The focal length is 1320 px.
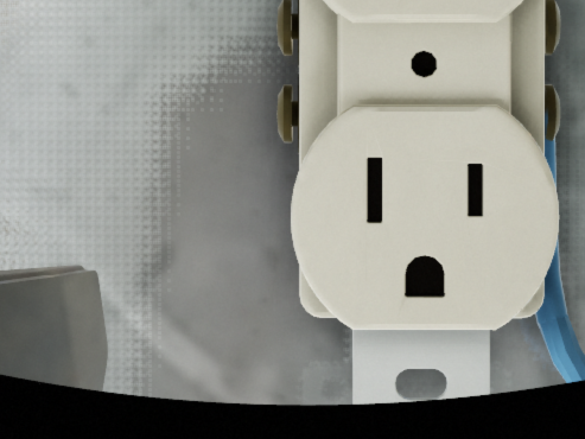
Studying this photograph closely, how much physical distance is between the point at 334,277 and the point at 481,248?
0.062 ft

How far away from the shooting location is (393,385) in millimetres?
174

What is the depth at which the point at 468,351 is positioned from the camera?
17.4cm

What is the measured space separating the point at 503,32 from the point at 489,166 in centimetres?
1.7

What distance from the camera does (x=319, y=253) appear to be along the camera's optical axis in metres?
0.167

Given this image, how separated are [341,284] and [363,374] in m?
0.014

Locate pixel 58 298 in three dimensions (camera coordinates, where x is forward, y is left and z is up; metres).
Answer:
(0.107, 0.019, -0.006)

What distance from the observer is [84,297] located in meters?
0.119

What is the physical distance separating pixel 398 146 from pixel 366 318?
0.073 feet

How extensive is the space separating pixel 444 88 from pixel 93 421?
152 millimetres

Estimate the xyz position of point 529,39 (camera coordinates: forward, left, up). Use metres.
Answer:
(0.171, -0.031, 0.023)

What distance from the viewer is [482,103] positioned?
0.549 feet

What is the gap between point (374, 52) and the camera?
0.549 ft

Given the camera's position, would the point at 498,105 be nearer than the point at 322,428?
No

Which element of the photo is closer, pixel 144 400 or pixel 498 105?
pixel 144 400

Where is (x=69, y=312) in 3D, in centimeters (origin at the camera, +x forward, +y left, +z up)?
(11.1, 1.9, -0.8)

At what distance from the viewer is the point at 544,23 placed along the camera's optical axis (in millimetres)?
171

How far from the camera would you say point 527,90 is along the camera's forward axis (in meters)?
0.171

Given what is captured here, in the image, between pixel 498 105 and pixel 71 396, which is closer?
pixel 71 396

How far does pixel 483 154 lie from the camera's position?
16.6 cm
